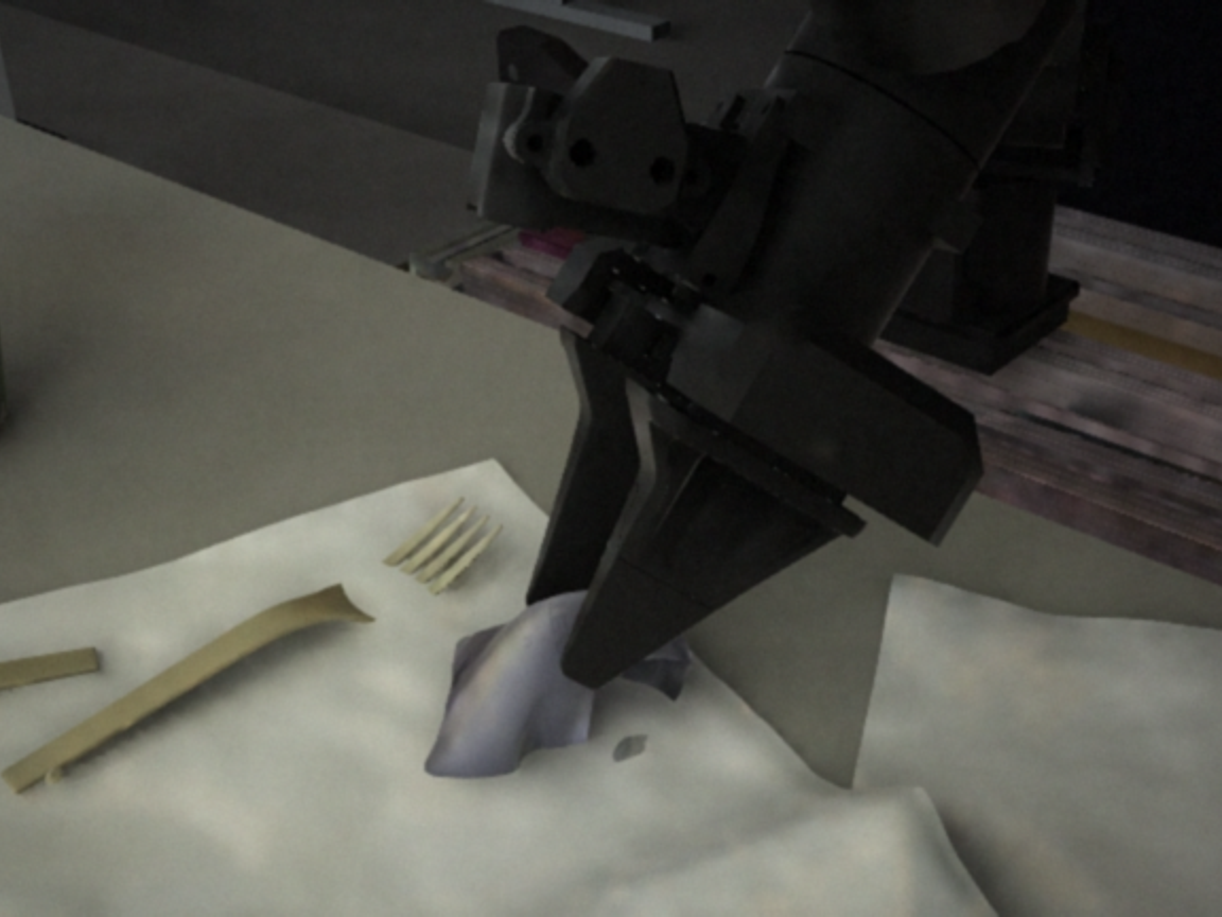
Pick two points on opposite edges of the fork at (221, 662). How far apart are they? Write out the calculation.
Physical span ≈ 9.8 cm
Opposite edges: (4, 768), (349, 601)
Span in pixels = √((349 - 4)² + (768 - 601)²) = 383 px
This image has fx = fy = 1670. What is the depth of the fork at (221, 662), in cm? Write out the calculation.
Distance = focal length · physical span / span in pixels = 1670 · 9.8 / 383 = 42.7 cm
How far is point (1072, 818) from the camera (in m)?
0.396
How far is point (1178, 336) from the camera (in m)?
0.752
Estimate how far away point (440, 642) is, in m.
0.456
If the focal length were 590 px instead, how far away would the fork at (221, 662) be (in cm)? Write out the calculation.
Distance = focal length · physical span / span in pixels = 590 · 9.8 / 383 = 15.1 cm
